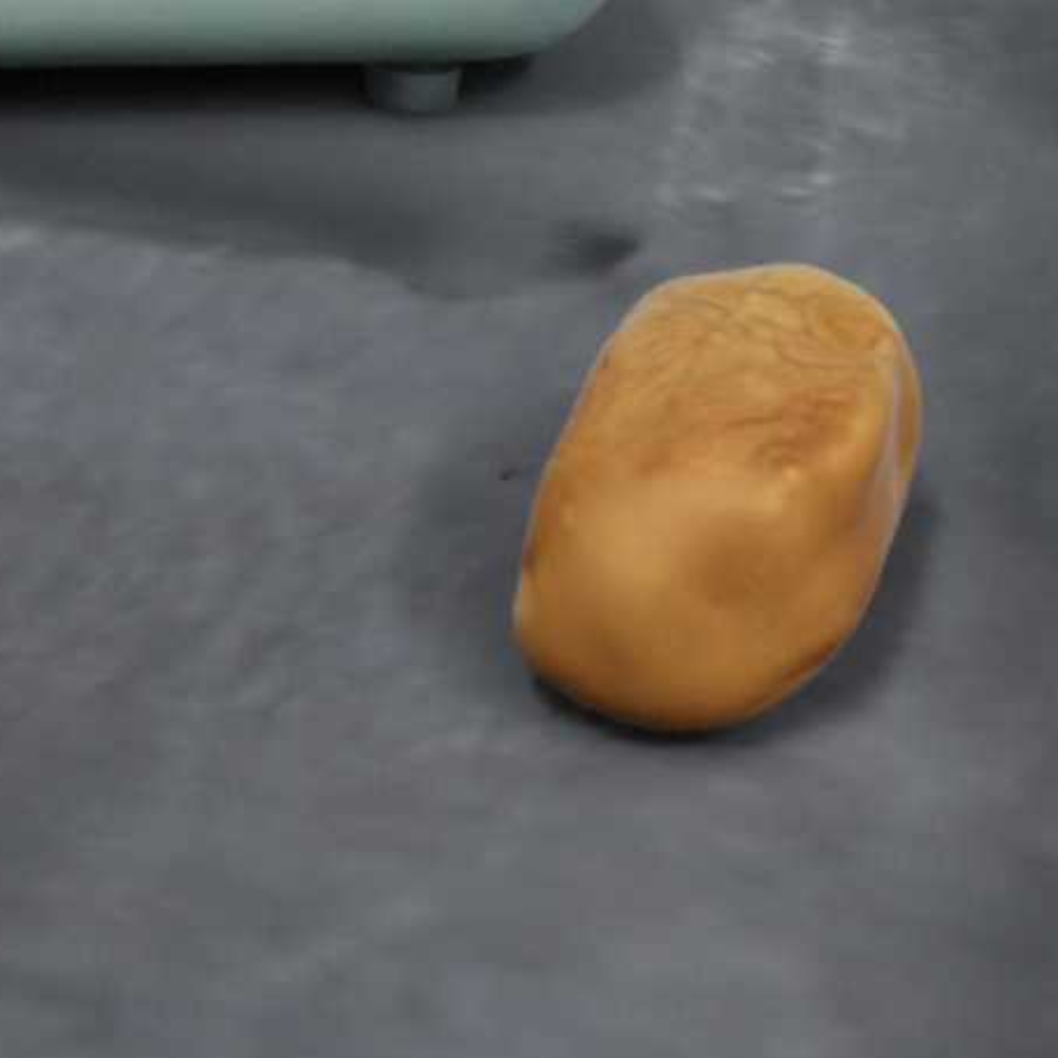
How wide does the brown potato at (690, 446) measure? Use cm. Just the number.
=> 5.3
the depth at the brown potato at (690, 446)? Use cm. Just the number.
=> 33.5
